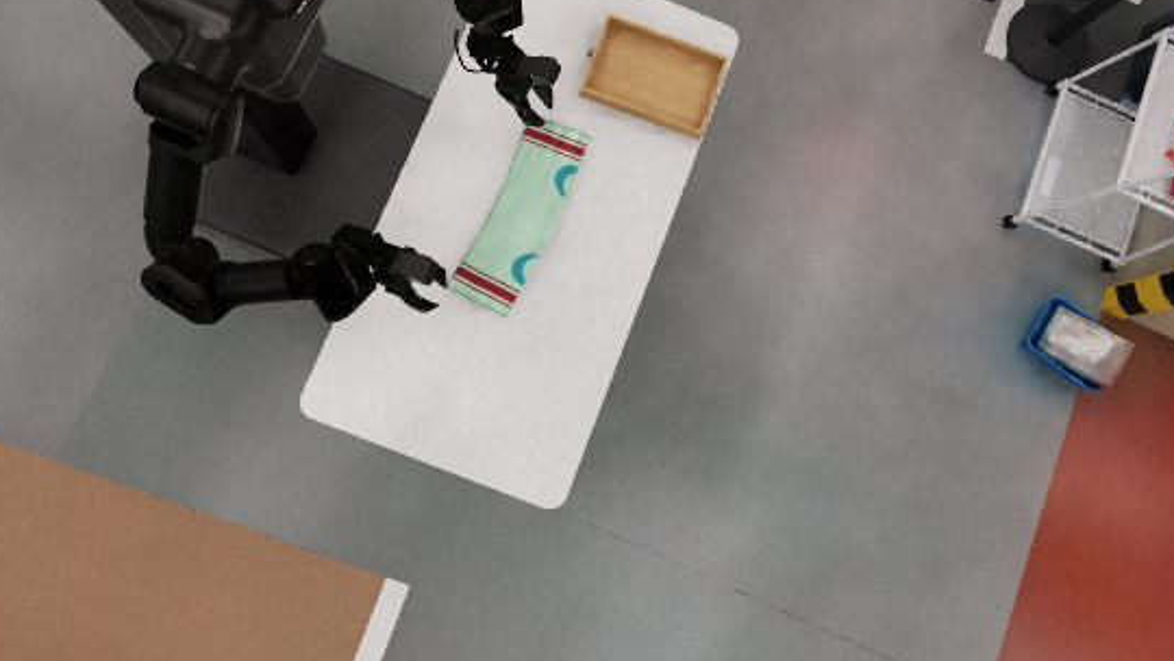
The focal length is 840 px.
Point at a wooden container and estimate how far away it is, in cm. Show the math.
Location: (664, 83)
Edge pixels: (587, 52), (714, 99)
Apparent span = √((714 − 587)² + (99 − 52)²) = 135 px
Physical span ≈ 31.4 cm
Depth = focal length × physical span ÷ apparent span = 840 × 31.4 ÷ 135 = 195.4 cm
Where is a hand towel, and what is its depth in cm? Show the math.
Location: (540, 177)
Edge pixels: (477, 304), (565, 126)
Apparent span = √((565 − 477)² + (304 − 126)²) = 199 px
Physical span ≈ 45.3 cm
Depth = focal length × physical span ÷ apparent span = 840 × 45.3 ÷ 199 = 191.2 cm
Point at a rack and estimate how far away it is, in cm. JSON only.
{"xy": [1122, 179], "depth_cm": 241.7}
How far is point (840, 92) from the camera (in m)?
2.888
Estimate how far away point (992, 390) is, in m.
2.788
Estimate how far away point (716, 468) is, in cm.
264.5
